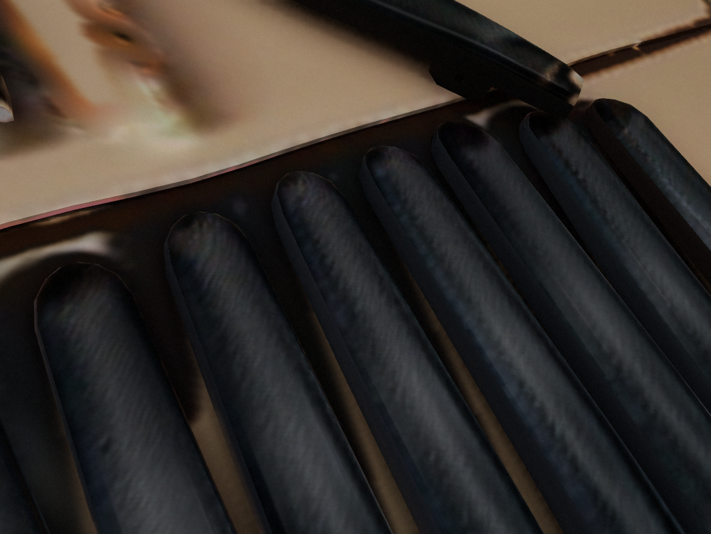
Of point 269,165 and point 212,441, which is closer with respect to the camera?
point 212,441

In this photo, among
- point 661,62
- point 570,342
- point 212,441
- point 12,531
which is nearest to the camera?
point 12,531

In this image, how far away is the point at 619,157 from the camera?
20.1 cm

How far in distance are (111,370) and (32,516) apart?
2.9 centimetres

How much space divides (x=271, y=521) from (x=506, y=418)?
60 mm

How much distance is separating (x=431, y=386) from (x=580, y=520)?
4.2cm

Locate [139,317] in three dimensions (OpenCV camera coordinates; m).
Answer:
(-0.048, 0.011, 0.132)

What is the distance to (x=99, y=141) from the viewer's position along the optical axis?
157 mm

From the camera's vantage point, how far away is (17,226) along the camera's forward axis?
14.3cm

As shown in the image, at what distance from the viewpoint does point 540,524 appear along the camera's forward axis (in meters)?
0.138

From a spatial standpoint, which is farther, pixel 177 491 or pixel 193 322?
pixel 193 322

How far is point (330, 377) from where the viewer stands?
0.143 m

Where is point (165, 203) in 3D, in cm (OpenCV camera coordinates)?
(-5.0, -1.7, 15.6)

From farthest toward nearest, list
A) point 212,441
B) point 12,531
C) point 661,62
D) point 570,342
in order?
point 661,62, point 570,342, point 212,441, point 12,531

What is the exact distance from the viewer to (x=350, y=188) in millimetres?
173

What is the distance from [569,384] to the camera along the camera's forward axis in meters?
0.141

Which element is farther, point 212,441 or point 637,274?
point 637,274

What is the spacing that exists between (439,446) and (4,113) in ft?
0.421

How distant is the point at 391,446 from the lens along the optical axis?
0.128 meters

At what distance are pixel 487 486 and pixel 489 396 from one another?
2.4 centimetres

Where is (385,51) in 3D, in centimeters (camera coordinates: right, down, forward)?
(1.0, -7.4, 20.2)

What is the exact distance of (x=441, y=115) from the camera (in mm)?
197
